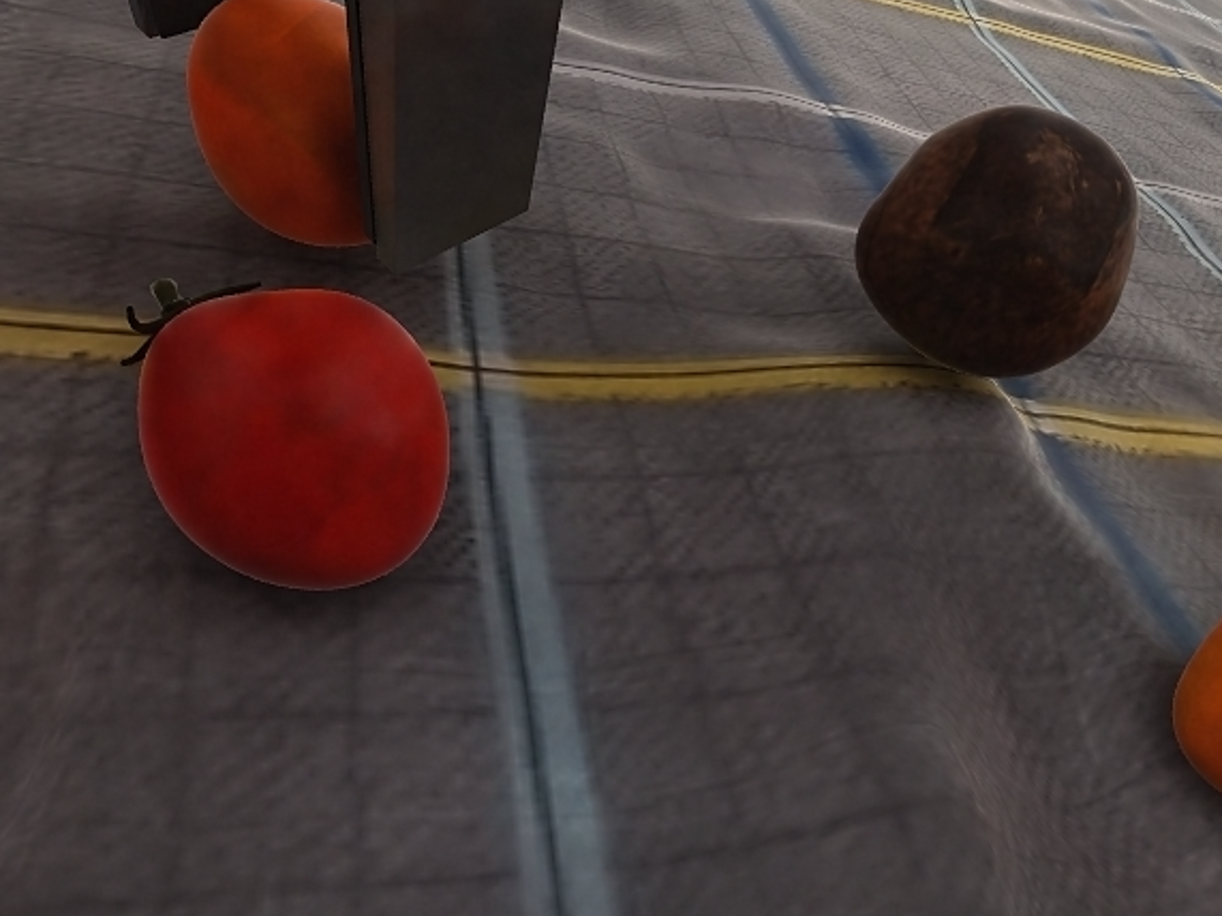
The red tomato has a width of 1.2 inches.
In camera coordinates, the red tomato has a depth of 3.3 inches.
